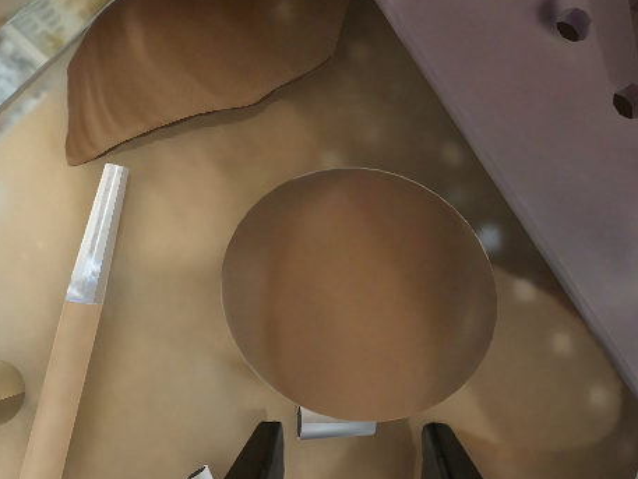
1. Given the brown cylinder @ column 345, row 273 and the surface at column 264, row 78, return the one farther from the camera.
The surface at column 264, row 78.
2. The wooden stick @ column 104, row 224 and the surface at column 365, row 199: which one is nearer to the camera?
The surface at column 365, row 199.
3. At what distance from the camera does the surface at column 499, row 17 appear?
0.071 m.
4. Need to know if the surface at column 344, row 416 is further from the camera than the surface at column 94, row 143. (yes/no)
No.
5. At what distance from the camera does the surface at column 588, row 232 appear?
0.067 m.
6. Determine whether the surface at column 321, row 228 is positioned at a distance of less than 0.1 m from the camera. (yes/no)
Yes.
